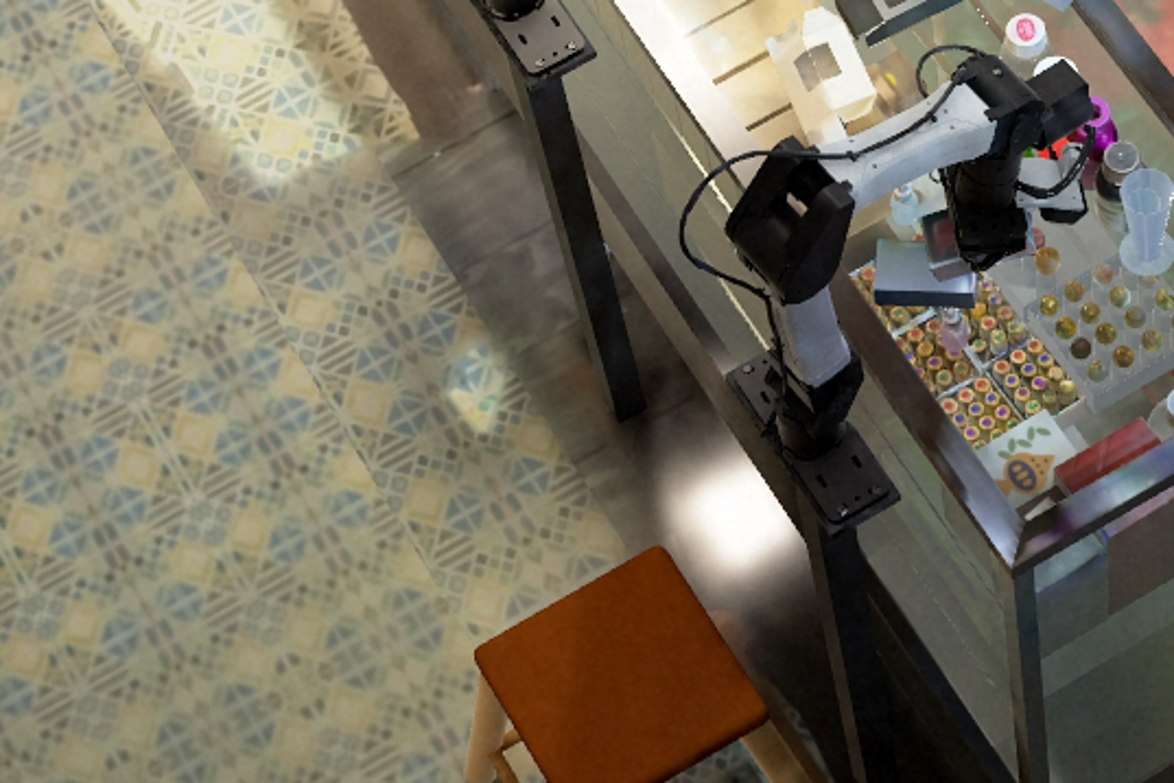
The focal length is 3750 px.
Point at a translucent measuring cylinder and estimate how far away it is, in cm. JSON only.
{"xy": [1148, 239], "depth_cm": 372.8}
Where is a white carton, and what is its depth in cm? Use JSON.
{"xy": [818, 90], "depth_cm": 389.9}
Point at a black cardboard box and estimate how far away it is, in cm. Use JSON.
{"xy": [877, 3], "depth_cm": 393.1}
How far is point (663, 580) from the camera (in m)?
4.223
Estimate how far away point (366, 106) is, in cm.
511.5
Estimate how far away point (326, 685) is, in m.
4.700
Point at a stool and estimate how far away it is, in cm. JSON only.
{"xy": [611, 648], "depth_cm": 418.9}
